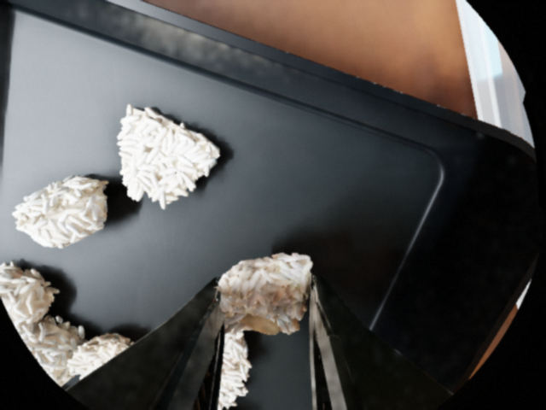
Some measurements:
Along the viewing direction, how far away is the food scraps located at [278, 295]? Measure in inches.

4 in

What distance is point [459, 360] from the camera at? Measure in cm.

10 cm

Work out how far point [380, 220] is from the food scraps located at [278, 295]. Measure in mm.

53 mm

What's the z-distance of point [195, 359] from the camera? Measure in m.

0.06 m

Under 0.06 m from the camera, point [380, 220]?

no

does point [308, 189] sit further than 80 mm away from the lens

yes

